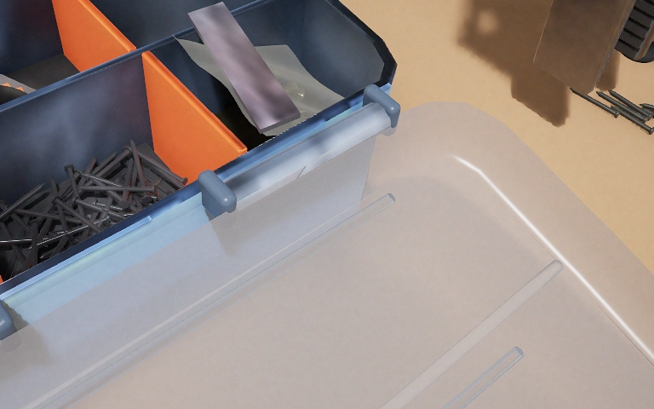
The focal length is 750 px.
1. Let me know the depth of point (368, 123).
17.9 centimetres.
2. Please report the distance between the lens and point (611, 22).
21.7 centimetres.
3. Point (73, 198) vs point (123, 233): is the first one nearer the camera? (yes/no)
No.
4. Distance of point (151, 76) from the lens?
19.3 centimetres.
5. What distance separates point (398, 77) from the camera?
27.8 centimetres.
